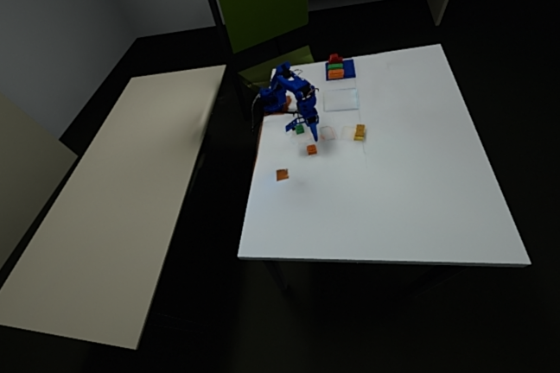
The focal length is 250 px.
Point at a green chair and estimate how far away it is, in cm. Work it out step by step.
Pixel: (249, 15)
Edge pixels: (225, 23), (307, 0)
Apparent size = √((307 − 225)² + (23 − 0)²) = 85 px
Real size ≈ 55.8 cm
Distance from the camera = focal length × real size ÷ apparent size = 250 × 55.8 ÷ 85 = 164.1 cm
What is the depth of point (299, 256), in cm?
74.3
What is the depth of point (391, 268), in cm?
133.6
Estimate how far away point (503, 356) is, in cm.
106.3
